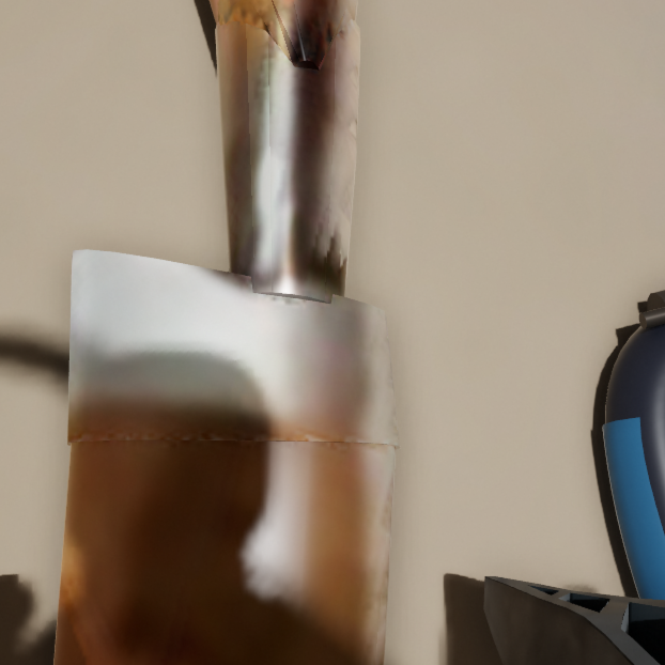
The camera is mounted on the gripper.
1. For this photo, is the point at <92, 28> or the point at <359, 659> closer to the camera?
point at <359, 659>
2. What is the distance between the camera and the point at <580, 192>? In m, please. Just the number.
0.166
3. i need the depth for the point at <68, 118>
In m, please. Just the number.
0.167
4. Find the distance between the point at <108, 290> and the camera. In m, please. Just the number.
0.134
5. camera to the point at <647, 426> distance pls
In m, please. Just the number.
0.142
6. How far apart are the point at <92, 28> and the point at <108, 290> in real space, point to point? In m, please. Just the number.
0.065
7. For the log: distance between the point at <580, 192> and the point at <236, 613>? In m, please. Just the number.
0.094
